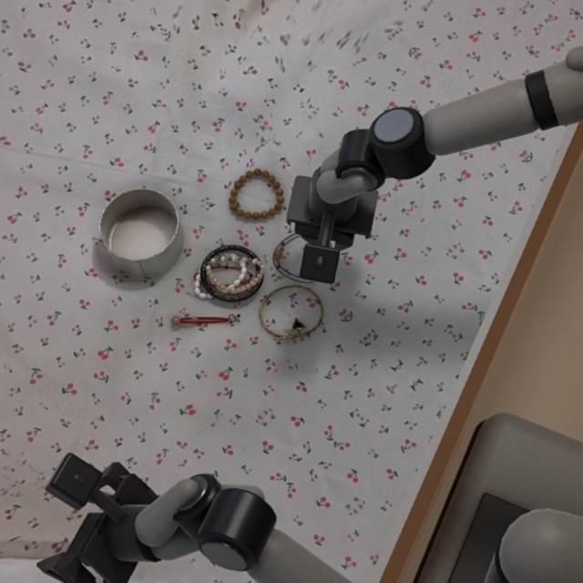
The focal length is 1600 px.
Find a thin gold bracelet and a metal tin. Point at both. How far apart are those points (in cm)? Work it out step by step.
Thin gold bracelet: at (297, 326), depth ≈ 197.0 cm
Metal tin: at (133, 248), depth ≈ 203.2 cm
Offset across the image ≈ 23.0 cm
Depth offset = 203.2 - 197.0 = 6.2 cm
Straight-line distance = √(offset across the image² + depth offset²) = √(23.0² + 6.2²) = 23.8 cm
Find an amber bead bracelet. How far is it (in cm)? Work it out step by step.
Location: (234, 191)
Edge pixels: (229, 197), (284, 191)
Span in the image = √((284 - 229)² + (197 - 191)²) = 55 px
Real span ≈ 7.0 cm
Depth = focal length · real span / span in the image = 1600 · 7.0 / 55 = 203.6 cm
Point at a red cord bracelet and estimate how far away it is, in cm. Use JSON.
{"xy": [176, 321], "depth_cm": 198.1}
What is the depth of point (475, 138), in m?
1.748
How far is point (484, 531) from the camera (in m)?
2.228
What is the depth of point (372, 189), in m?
1.821
